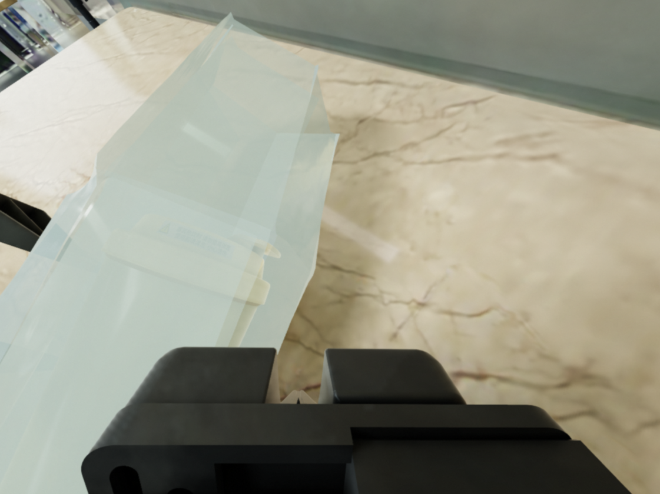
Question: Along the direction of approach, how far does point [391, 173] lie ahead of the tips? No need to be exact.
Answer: About 11 centimeters.

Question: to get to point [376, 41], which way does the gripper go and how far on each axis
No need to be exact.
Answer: 8 centimeters right, 24 centimeters up and 20 centimeters forward.

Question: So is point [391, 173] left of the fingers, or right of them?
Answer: Right.

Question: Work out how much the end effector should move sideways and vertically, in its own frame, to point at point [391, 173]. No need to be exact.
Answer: 8 centimeters right and 11 centimeters up.

